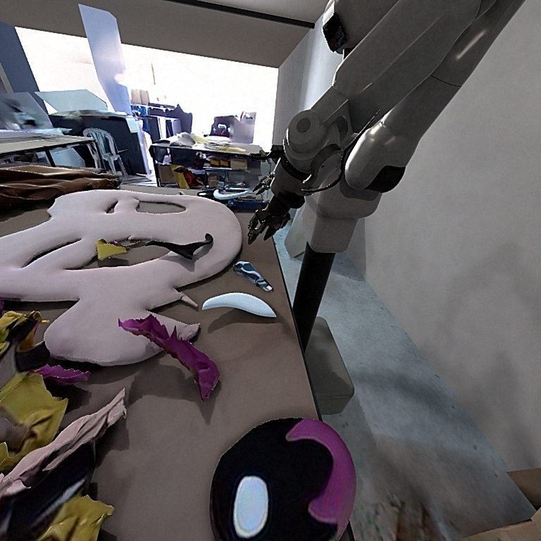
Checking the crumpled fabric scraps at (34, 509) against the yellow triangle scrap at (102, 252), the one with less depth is the crumpled fabric scraps.
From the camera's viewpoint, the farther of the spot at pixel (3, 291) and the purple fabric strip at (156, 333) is the spot at pixel (3, 291).
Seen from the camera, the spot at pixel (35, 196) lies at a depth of 0.902 m.
